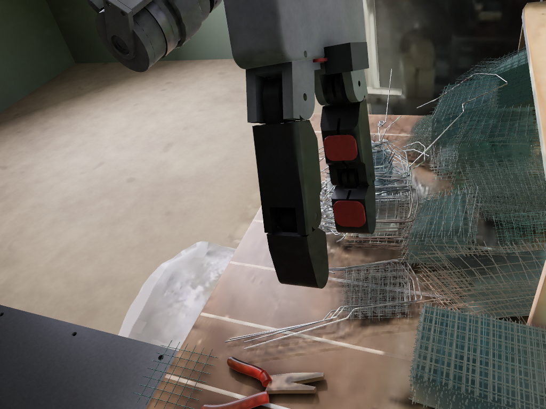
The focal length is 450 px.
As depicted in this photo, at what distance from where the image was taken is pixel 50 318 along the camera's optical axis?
89.2 cm

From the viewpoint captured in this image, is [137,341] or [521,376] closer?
[521,376]

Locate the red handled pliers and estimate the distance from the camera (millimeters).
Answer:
[274,386], 496 millimeters

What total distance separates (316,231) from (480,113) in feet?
1.441

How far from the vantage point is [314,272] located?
369 mm

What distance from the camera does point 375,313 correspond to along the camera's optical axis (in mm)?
555

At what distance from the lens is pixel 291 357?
0.530 metres

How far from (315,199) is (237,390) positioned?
0.886ft

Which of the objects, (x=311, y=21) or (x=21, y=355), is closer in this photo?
(x=311, y=21)

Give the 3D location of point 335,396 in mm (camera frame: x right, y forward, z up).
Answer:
(67, 484, -207)

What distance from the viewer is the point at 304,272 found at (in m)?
0.374

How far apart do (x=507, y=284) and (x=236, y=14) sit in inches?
15.08

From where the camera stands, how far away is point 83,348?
0.821 metres

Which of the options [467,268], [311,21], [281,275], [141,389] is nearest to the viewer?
[311,21]

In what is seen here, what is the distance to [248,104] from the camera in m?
0.350

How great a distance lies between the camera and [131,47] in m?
0.483

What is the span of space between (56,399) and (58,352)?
98mm

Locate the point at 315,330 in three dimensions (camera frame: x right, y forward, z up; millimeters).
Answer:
(53, 552, -155)
